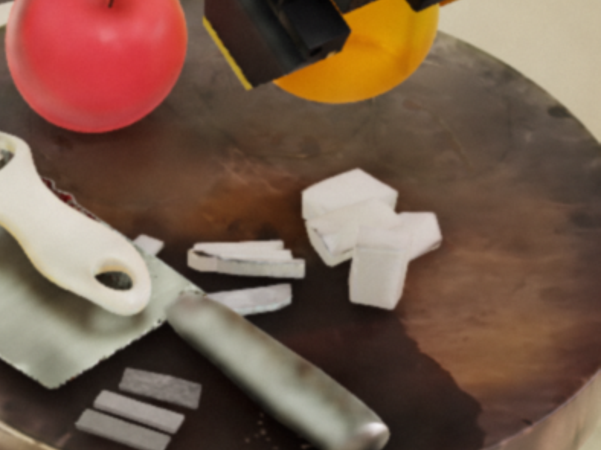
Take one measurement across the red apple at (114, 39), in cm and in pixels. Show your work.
Real size ≈ 7.4 cm
Edge pixels: (6, 39), (187, 39)
Size in the image = 187 - 6 = 181 px
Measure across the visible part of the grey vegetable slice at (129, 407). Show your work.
Real size ≈ 3.3 cm
Edge pixels: (97, 397), (181, 425)
Size in the image = √((181 - 97)² + (425 - 397)²) = 89 px
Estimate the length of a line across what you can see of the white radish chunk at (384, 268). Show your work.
Real size ≈ 2.1 cm
Edge pixels: (352, 262), (405, 272)
Size in the image = √((405 - 352)² + (272 - 262)²) = 54 px
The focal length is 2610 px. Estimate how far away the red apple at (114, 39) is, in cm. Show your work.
Distance from the camera = focal length × real size / size in the image = 2610 × 7.4 / 181 = 106.7 cm
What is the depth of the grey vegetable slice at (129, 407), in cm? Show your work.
Distance from the camera = focal length × real size / size in the image = 2610 × 3.3 / 89 = 96.8 cm
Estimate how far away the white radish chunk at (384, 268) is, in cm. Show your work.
Distance from the camera = focal length × real size / size in the image = 2610 × 2.1 / 54 = 101.5 cm
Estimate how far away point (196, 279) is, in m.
1.009
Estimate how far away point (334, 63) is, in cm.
101.3
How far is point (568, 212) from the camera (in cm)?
104.3
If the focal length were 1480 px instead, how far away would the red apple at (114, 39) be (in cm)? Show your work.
Distance from the camera = focal length × real size / size in the image = 1480 × 7.4 / 181 = 60.5 cm
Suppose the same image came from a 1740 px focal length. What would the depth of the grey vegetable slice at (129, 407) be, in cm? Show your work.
Distance from the camera = focal length × real size / size in the image = 1740 × 3.3 / 89 = 64.5 cm
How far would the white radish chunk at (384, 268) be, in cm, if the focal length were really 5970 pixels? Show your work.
Distance from the camera = focal length × real size / size in the image = 5970 × 2.1 / 54 = 232.2 cm
